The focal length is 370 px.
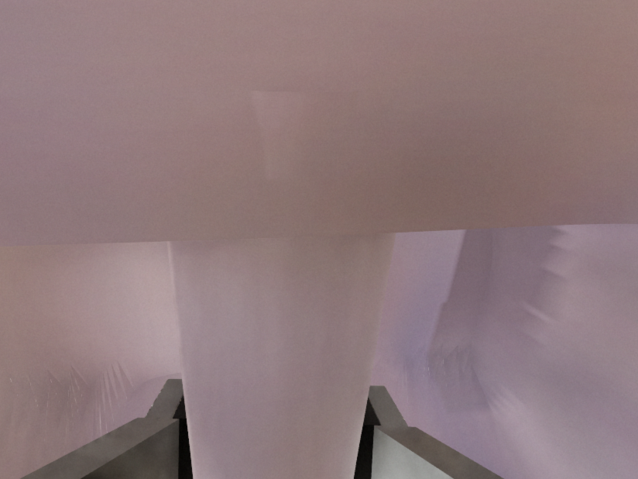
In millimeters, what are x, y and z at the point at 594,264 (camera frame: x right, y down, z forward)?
(54, 5, 83)

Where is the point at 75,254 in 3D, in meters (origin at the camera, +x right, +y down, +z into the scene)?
(-0.053, 0.003, 0.075)

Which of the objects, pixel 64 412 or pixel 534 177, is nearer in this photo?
pixel 534 177

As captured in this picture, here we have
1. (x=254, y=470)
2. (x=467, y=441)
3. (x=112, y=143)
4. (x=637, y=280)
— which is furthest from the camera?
(x=467, y=441)

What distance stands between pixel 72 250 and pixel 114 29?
0.065m

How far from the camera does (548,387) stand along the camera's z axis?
0.325 feet

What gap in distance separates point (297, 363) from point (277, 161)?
2.4 centimetres

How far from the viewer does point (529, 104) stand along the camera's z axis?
0.120 feet

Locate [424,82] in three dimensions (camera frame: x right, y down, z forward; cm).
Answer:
(0.9, -1.4, 3.3)

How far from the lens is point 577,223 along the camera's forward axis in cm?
4.5

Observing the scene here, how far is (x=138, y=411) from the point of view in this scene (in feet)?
0.304

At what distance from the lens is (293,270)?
38mm

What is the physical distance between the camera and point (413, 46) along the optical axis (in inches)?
1.25

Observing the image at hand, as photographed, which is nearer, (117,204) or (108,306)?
(117,204)

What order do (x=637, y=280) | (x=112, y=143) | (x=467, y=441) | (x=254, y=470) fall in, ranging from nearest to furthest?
(x=112, y=143), (x=254, y=470), (x=637, y=280), (x=467, y=441)

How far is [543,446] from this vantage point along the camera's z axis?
0.101 m

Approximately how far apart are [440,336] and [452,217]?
8.2 cm

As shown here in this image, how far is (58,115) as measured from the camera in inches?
1.06

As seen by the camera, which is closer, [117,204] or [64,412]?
[117,204]

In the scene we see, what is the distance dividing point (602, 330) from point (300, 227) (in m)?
0.078

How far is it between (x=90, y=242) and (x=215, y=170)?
1.4 cm

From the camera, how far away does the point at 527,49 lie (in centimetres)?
3.4

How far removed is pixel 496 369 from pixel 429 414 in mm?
23
